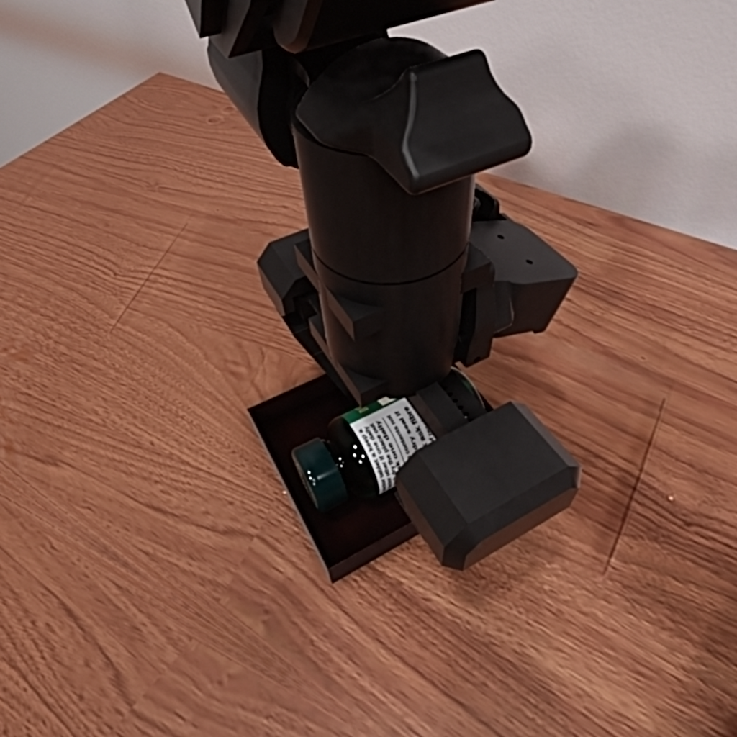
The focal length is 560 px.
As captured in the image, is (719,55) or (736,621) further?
(719,55)

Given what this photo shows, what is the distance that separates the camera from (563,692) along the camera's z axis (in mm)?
265

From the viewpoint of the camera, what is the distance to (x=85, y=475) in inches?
13.83

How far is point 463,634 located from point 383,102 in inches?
9.86

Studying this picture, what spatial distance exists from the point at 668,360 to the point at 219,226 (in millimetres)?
379

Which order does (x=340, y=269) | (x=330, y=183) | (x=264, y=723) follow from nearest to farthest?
(x=330, y=183)
(x=340, y=269)
(x=264, y=723)

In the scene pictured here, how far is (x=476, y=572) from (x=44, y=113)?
105.6 cm

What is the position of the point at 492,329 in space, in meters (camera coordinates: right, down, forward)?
(0.050, -0.016, 0.227)

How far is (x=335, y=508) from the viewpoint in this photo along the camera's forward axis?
32.7 centimetres

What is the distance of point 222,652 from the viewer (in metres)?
0.283

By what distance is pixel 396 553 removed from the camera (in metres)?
0.310

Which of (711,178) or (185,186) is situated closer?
(711,178)

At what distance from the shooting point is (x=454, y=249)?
0.184 meters

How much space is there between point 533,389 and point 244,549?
0.684ft

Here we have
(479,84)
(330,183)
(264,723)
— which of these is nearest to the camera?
(479,84)

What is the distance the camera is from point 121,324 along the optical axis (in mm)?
432

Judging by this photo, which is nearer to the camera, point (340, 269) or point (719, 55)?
point (340, 269)

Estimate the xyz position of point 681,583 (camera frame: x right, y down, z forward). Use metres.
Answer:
(0.163, 0.112, 0.292)

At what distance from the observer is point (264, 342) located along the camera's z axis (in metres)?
0.413

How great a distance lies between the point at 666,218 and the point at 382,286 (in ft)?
1.265

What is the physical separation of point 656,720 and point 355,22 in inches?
11.90

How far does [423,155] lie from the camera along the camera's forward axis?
5.17 inches

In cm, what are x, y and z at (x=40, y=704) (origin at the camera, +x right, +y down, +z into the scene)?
(-15.9, 16.3, 27.3)
